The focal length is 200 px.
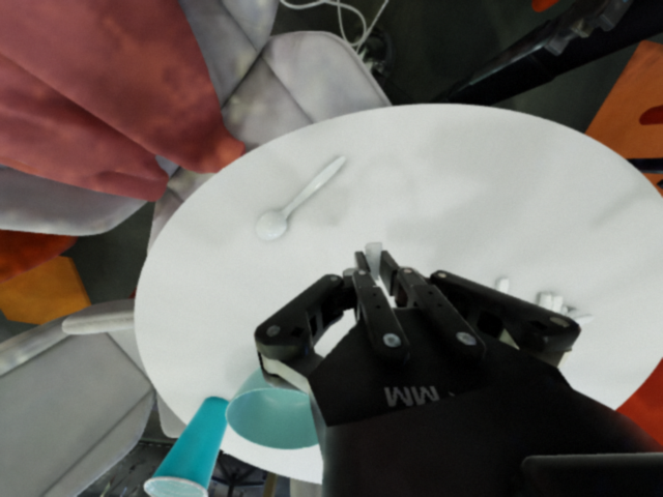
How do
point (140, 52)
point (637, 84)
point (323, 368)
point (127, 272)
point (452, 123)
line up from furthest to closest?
point (127, 272) → point (637, 84) → point (140, 52) → point (452, 123) → point (323, 368)

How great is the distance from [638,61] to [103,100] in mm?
1601

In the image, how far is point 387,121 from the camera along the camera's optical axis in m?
0.197

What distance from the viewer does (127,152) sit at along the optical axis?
1.091ft

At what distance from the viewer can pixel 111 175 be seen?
0.351 m

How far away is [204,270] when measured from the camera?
274 millimetres

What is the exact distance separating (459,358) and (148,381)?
1265mm

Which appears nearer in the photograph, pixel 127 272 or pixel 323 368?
pixel 323 368

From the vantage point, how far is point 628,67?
0.739 m

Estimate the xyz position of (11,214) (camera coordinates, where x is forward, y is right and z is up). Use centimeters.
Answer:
(28.9, -47.3, 5.0)

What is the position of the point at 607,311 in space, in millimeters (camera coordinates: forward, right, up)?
(287, 406, -92)

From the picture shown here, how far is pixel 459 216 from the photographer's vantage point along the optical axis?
235 mm

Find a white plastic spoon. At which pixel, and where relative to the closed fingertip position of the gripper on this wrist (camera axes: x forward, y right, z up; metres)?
[271,226], offset (0.061, -0.103, 0.037)

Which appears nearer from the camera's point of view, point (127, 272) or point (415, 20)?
point (415, 20)

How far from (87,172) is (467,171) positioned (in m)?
0.538

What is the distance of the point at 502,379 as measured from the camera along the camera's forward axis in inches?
2.39

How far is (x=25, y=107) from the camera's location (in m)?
0.223

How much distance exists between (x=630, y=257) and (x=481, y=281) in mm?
182
